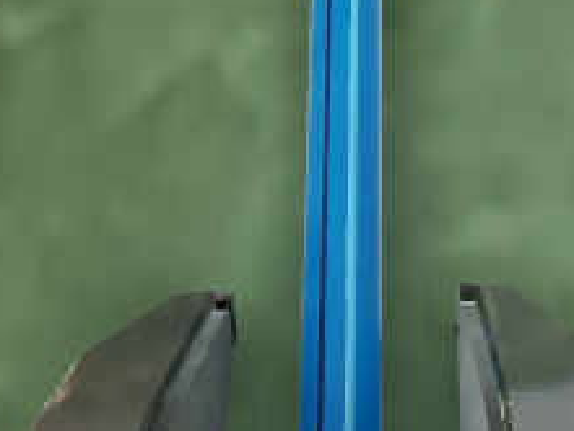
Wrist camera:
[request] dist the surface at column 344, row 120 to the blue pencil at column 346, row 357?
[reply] approximately 2.2cm
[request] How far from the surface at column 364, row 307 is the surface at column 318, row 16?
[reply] approximately 3.0cm
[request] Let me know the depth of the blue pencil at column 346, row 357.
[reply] approximately 10.3cm
